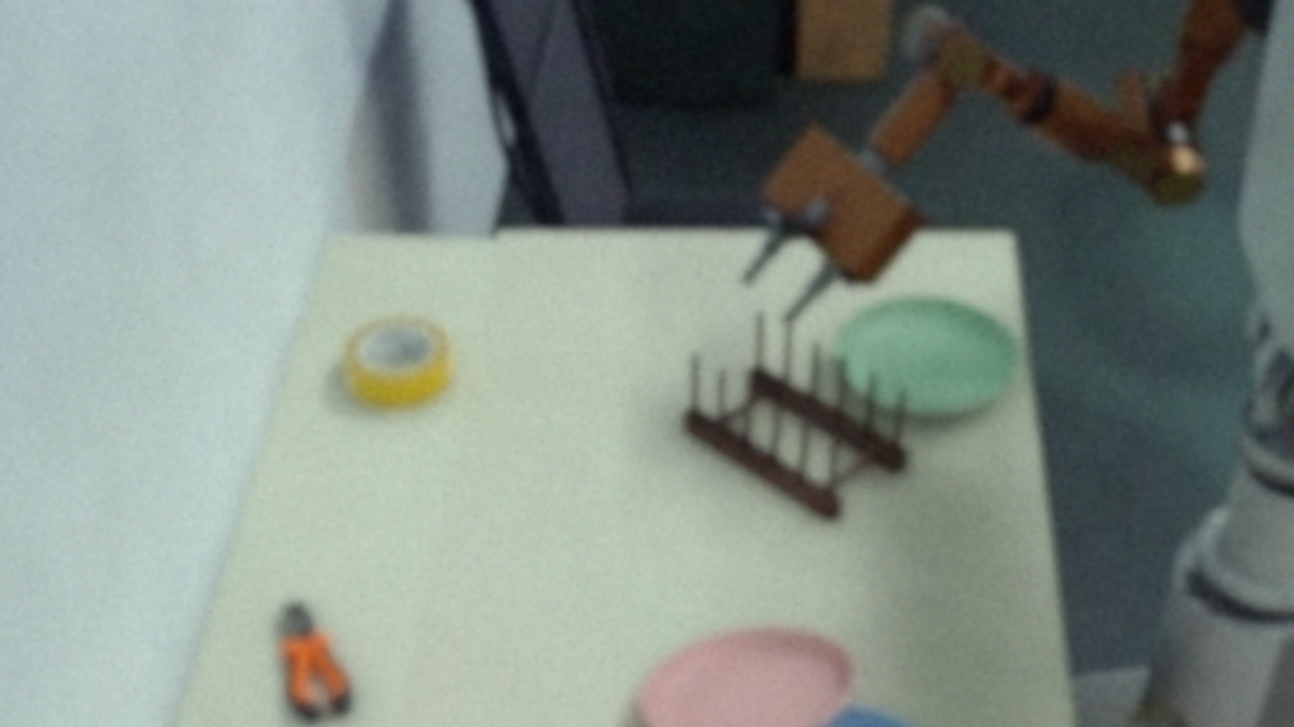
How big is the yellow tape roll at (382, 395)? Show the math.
Actual size ≈ 11.2 cm
Edge pixels: (345, 369), (450, 357)
Size in pixels = √((450 − 345)² + (369 − 357)²) = 106 px
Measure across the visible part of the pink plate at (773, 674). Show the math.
Actual size ≈ 18.7 cm
Edge pixels: (640, 691), (850, 691)
Size in pixels = 850 − 640 = 210 px
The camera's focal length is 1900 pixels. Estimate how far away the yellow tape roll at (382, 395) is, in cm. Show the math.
Distance = focal length × actual size / size in pixels = 1900 × 11.2 / 106 = 200.8 cm
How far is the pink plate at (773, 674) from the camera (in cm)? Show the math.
Distance = focal length × actual size / size in pixels = 1900 × 18.7 / 210 = 169.2 cm
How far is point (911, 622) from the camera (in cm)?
178.2
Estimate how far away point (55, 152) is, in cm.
139.6
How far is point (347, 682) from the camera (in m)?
1.73
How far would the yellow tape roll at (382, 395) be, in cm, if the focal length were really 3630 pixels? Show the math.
Distance = focal length × actual size / size in pixels = 3630 × 11.2 / 106 = 383.5 cm
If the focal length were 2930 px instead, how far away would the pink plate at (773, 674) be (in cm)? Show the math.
Distance = focal length × actual size / size in pixels = 2930 × 18.7 / 210 = 260.9 cm
